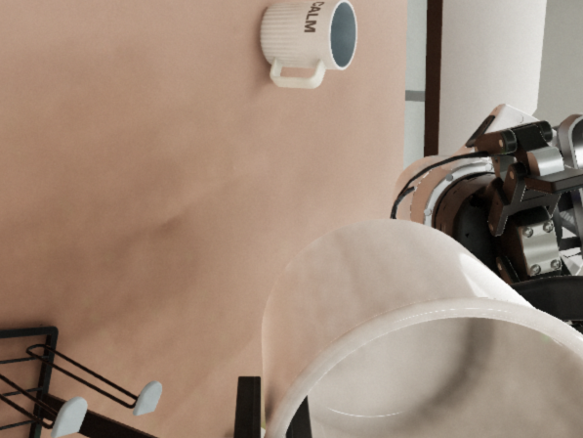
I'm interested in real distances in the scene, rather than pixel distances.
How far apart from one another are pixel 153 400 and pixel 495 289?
0.32m

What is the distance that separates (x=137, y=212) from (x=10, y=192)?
5.87 inches

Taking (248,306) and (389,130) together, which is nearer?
(248,306)

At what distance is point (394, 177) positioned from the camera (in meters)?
1.27

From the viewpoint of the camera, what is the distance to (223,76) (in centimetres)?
71.1

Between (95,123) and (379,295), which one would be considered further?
(95,123)

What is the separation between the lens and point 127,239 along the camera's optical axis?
0.61 metres

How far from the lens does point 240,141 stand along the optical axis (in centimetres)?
76.2

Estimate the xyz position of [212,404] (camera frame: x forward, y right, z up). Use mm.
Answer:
(791, -99, -229)

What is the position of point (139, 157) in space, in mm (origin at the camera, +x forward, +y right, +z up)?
(608, -147, 59)

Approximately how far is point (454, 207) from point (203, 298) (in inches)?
14.85

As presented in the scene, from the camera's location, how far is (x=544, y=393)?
20.0 centimetres

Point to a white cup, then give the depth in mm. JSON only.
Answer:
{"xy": [283, 33], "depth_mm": 743}

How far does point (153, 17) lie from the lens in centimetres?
59.8

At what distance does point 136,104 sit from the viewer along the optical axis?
594 mm

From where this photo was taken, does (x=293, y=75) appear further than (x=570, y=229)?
Yes

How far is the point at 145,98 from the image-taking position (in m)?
0.60

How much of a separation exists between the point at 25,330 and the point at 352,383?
352 millimetres
